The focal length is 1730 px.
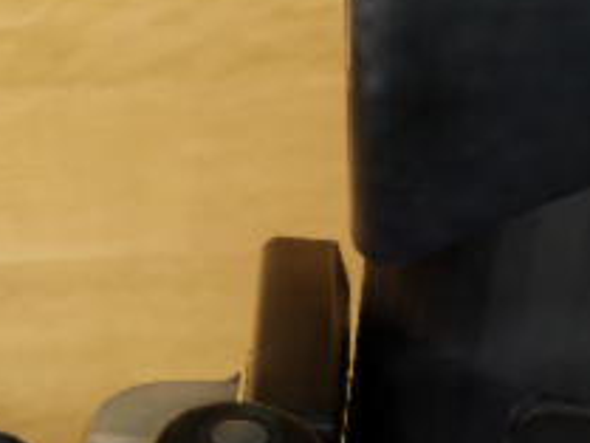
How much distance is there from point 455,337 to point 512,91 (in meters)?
0.024

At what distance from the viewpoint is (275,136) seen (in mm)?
234

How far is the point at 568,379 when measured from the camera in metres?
0.129

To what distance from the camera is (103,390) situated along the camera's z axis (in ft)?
0.806

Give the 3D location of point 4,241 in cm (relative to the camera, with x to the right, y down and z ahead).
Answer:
(-4.0, 0.3, 23.8)

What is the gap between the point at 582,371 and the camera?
0.421 ft

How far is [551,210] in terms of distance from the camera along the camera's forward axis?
125mm

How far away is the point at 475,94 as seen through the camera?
117mm

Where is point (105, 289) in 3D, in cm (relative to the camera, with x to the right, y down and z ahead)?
(-2.6, 0.9, 24.1)

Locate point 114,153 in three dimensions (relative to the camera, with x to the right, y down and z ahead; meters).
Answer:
(-0.024, -0.009, 0.234)

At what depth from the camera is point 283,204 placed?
0.778 feet

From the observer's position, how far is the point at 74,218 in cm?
23.7

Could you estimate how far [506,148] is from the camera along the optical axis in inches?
4.74
